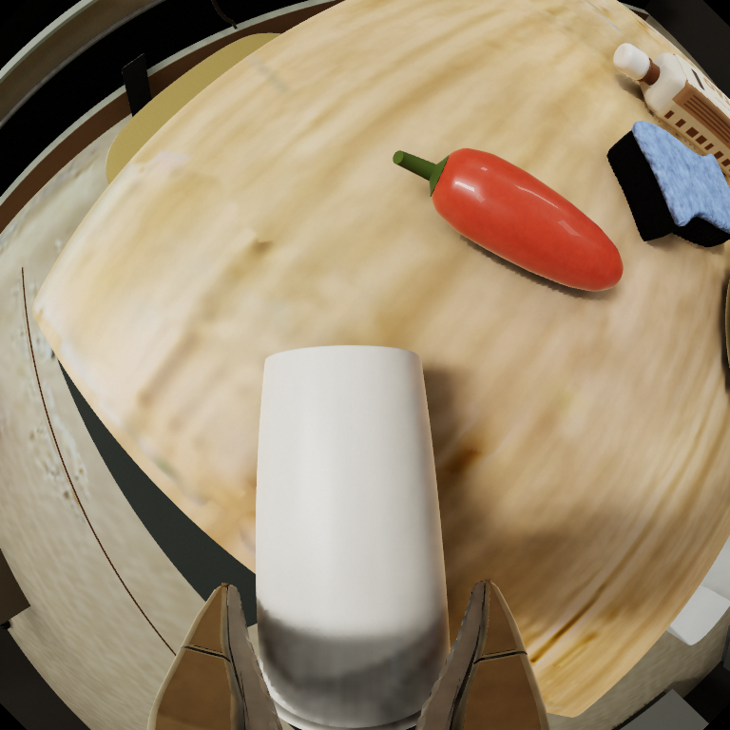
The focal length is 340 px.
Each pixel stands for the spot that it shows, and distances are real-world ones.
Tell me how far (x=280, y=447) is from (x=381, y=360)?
4.2cm

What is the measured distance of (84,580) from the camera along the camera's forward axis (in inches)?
23.73

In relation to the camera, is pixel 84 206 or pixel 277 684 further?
pixel 84 206

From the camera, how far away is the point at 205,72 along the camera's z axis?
0.558m

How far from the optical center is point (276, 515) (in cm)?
10.1

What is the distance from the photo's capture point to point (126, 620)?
598mm

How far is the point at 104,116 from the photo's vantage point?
608mm

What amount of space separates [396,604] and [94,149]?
1.242m

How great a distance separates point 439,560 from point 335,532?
45mm

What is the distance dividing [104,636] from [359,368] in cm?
125.6

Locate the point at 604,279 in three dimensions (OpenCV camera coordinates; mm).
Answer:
(121, -43, 140)

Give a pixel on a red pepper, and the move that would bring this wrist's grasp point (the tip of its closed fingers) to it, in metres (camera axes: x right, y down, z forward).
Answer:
[519, 222], offset (0.072, -0.161, 0.008)

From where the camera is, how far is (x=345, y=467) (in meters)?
0.098

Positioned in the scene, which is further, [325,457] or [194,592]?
[194,592]

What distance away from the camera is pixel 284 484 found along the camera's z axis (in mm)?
101

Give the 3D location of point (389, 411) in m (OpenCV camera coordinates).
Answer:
(0.008, 0.014, 0.106)

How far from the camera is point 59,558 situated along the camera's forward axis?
605 millimetres

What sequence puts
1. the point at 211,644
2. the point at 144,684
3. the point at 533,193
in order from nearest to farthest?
the point at 211,644, the point at 533,193, the point at 144,684
